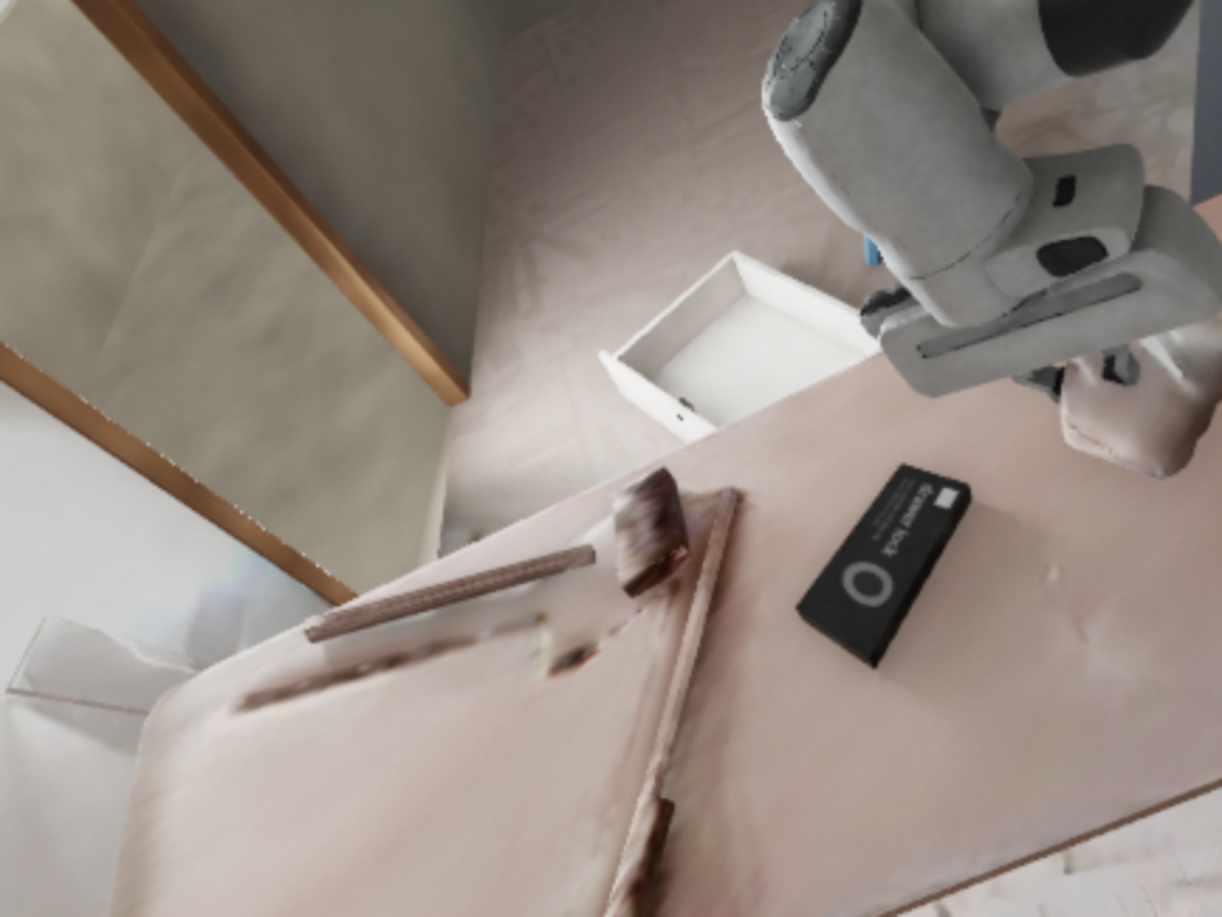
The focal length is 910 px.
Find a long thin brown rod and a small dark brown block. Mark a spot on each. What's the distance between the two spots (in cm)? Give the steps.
Long thin brown rod: at (656, 830), depth ≈ 59.5 cm
Small dark brown block: at (653, 545), depth ≈ 71.5 cm
Difference across the image ≈ 18.4 cm
Depth difference = 71.5 − 59.5 = 12.0 cm
Total distance = √(difference across the image² + depth difference²) = √(18.4² + 12.0²) = 22.0 cm
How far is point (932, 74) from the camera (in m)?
0.44
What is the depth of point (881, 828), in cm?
56.1
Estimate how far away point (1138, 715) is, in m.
0.54
